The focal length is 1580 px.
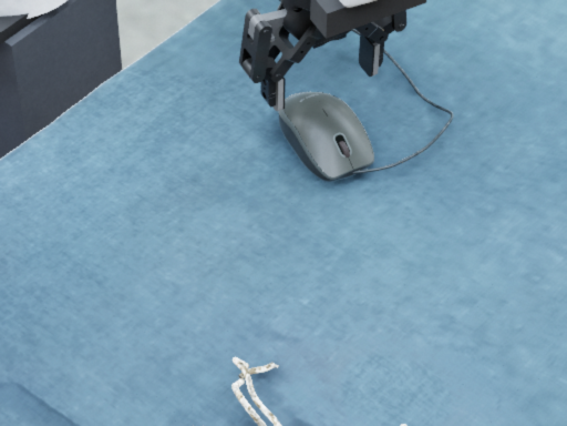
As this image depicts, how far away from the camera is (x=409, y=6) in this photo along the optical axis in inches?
48.41

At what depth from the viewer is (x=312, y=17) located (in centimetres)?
121.6

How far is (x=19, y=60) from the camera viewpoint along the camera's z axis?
1.523 meters

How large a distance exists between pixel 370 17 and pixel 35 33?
1.422 ft

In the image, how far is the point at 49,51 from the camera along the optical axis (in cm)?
155.4

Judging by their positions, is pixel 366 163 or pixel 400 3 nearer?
pixel 400 3

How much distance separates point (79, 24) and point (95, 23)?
0.026m

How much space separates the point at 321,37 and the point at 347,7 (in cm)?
10.8

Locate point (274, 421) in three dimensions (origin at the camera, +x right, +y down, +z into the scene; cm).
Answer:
(-0.7, 15.3, 116.9)

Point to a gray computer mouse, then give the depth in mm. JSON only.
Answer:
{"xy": [320, 143], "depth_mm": 1377}

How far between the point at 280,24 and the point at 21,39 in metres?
0.336

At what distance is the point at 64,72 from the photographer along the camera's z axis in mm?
1592

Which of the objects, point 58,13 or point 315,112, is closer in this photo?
point 315,112

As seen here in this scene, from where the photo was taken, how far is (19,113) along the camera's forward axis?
5.158 ft

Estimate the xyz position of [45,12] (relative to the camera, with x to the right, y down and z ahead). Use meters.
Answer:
(-0.228, -0.192, 1.523)

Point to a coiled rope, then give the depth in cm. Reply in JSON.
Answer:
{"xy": [235, 387], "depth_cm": 117.6}

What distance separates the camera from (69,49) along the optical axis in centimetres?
157.9

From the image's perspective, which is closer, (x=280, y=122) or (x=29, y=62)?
(x=280, y=122)

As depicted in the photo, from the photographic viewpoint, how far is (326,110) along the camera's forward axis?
54.70 inches
